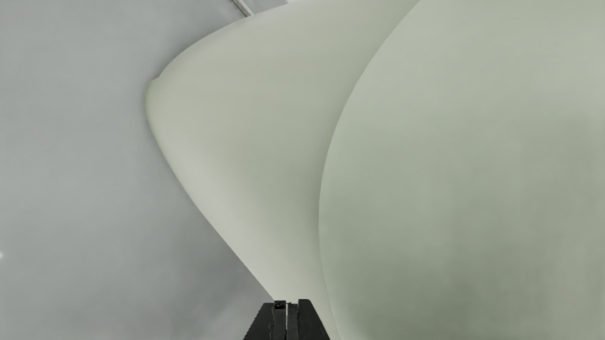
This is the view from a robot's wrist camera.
### Give me the range from the camera to the spot at pixel column 64, row 68. A rough figure will do. Tell me briefly.
36 cm.

### In terms of distance from the camera, by what margin does the spot at pixel column 4, row 40 exceed the spot at pixel column 310, row 46? A rough figure will do. Tell me briefly.
Around 18 cm deeper.

### How much distance separates the camera from the spot at pixel column 61, row 116? A rough figure will do. Answer in a sentence.
The depth is 37 cm.

### How far is the spot at pixel column 569, row 271 from where the picture was taken? A rough figure will do. Tell me briefly.
Maybe 6 cm.

